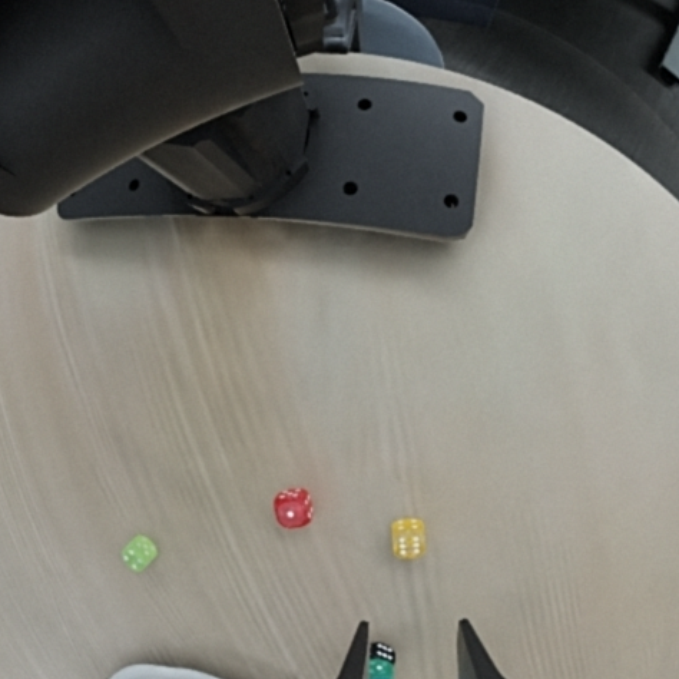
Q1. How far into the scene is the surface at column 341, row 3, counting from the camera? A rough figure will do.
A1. 0.15 metres

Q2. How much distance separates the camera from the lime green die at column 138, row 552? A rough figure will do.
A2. 0.18 metres

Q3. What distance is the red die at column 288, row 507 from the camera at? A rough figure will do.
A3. 0.17 metres

